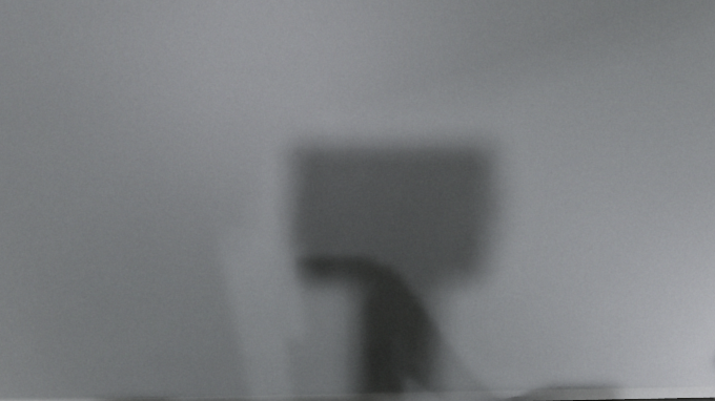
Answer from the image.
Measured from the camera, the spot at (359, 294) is 9.1 centimetres away.
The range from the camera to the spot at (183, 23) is 7.5 centimetres.
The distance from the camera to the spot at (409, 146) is 8.2 centimetres.
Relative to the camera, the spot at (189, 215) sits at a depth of 8.5 centimetres.
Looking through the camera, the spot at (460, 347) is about 9.5 centimetres away.
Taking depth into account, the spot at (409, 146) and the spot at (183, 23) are 5.2 centimetres apart.
